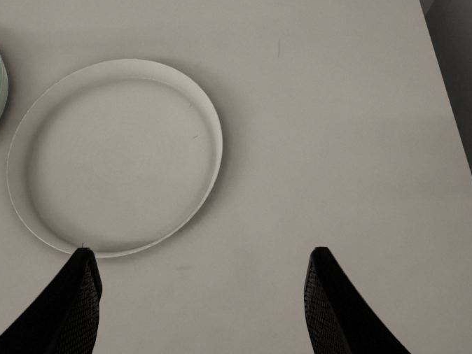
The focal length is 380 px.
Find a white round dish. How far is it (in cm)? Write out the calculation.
Pixel: (142, 181)
Edges: (14, 208), (214, 108)
Apparent size = √((214 − 14)² + (208 − 108)²) = 224 px
Physical size ≈ 18.7 cm
Distance from the camera = focal length × physical size ÷ apparent size = 380 × 18.7 ÷ 224 = 31.7 cm
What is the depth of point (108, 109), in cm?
36.2
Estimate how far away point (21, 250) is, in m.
0.313
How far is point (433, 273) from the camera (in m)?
0.285
